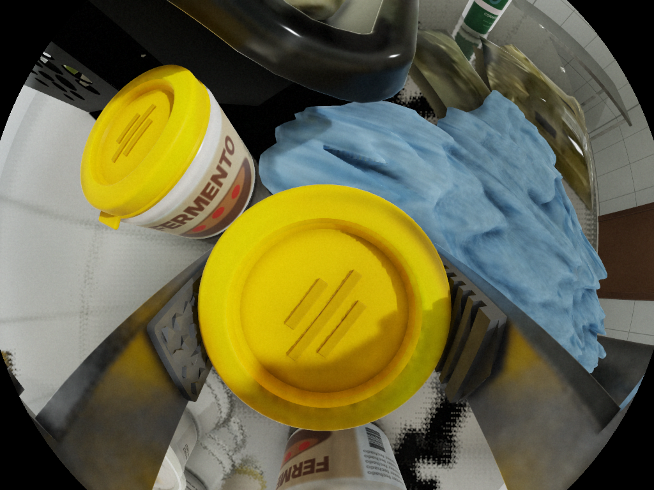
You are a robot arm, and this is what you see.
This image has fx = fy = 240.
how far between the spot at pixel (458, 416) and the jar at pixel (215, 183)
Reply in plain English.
The distance separating the spot at pixel (458, 416) and the jar at pixel (215, 183) is roughly 167 millimeters.
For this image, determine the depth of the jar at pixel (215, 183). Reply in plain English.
The z-distance from the camera to the jar at pixel (215, 183) is 72 millimeters.
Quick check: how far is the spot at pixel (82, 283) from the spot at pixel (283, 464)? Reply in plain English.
The Euclidean distance from the spot at pixel (82, 283) to the spot at pixel (283, 464) measures 175 millimeters.
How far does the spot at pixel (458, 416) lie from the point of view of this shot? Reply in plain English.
The spot at pixel (458, 416) sits 97 millimeters from the camera.
